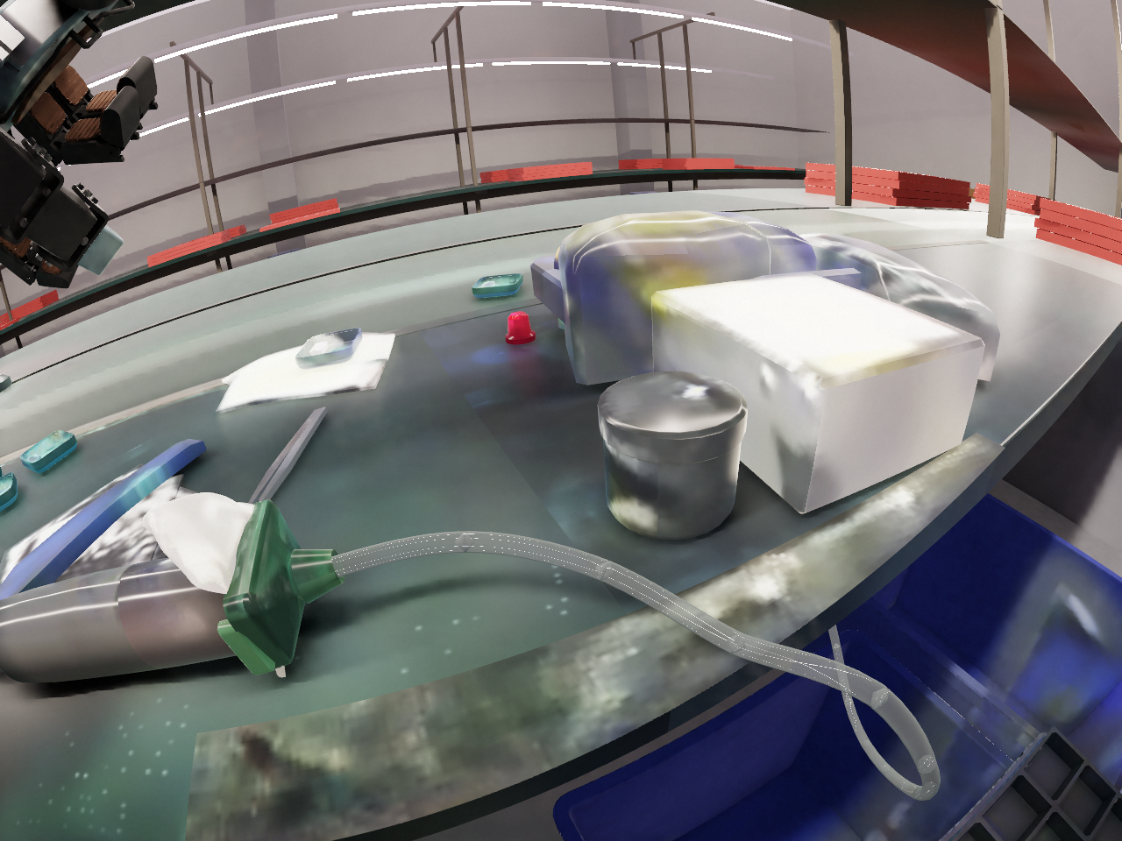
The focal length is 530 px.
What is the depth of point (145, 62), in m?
0.166
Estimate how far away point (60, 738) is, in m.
0.076
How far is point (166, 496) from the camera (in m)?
0.177
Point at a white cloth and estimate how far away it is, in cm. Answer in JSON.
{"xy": [249, 391], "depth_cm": 27.3}
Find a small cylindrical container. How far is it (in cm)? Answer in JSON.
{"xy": [657, 462], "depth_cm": 13.0}
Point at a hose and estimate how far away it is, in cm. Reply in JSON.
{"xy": [827, 669], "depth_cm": 8.9}
